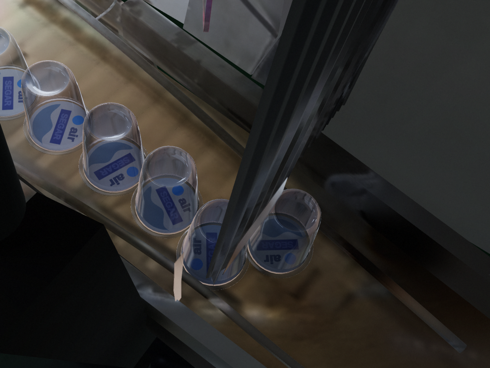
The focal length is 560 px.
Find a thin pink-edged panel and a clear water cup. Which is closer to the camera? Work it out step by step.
Thin pink-edged panel: pixel (206, 7), depth ≈ 44.1 cm
Clear water cup: pixel (68, 109), depth ≈ 55.1 cm
Comparison: 44.1 < 55.1
Answer: thin pink-edged panel
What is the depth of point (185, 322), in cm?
51.6
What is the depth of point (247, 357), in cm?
51.0
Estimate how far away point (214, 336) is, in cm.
51.4
